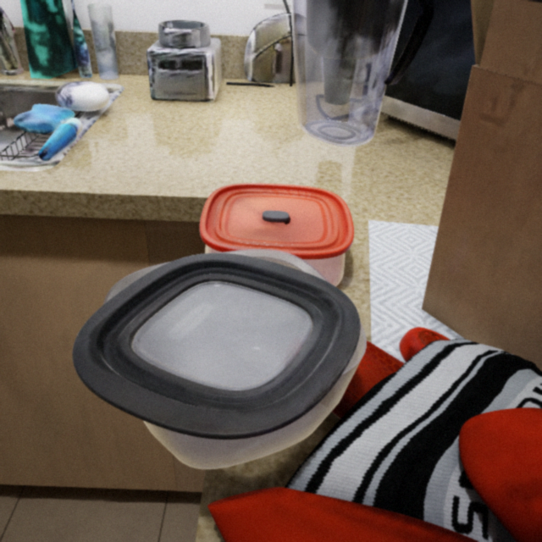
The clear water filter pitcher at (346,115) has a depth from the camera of 0.847 m.
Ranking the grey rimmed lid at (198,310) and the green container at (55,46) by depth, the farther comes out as the green container.
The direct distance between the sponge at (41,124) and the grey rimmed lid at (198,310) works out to 0.667 m.
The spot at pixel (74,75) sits 1.210 m from the camera.
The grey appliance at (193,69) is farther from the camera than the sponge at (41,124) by 0.149 m.
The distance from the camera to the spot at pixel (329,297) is 0.384 m.
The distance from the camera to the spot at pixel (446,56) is 0.846 m.
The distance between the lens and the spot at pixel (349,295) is 0.549 m.
